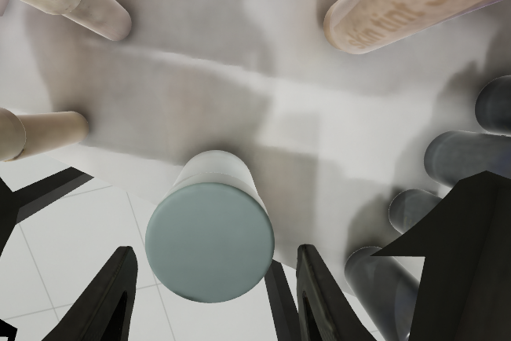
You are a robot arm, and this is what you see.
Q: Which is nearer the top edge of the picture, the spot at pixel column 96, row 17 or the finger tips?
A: the spot at pixel column 96, row 17
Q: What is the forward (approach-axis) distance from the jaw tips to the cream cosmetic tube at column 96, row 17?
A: 0.060 m
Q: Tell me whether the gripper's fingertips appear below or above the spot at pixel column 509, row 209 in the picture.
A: below
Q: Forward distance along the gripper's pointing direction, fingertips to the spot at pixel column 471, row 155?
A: 0.038 m
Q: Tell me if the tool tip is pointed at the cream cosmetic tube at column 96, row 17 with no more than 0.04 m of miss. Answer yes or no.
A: no
